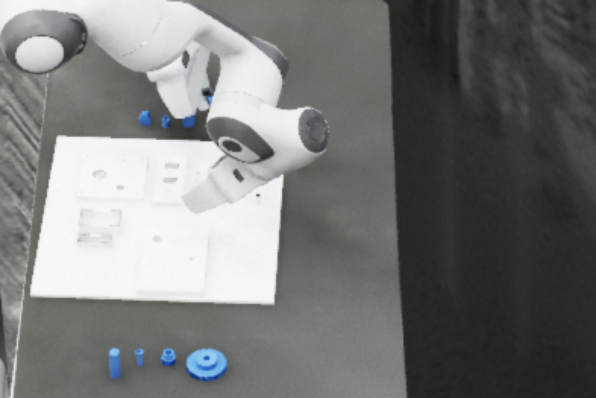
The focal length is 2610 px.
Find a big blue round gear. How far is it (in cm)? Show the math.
Position in the image: (216, 360)
Endpoints: (186, 364), (227, 364)
Size in pixels = 227 - 186 = 41 px
Actual size ≈ 6.2 cm
Distance from the camera = focal length * actual size / size in pixels = 2610 * 6.2 / 41 = 394.7 cm
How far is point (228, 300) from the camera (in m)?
4.139
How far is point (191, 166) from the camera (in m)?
4.377
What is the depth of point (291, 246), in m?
4.249
